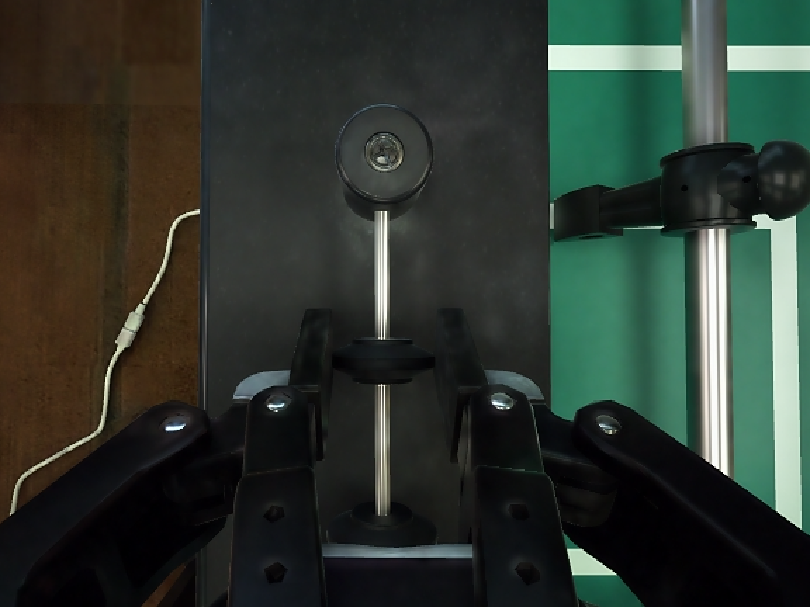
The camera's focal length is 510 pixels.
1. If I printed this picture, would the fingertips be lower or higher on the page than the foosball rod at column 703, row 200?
lower
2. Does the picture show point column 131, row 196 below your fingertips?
no
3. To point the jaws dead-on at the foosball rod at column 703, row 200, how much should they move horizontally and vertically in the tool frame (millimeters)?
right 124; up 18
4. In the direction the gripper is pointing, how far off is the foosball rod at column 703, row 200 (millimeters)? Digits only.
68
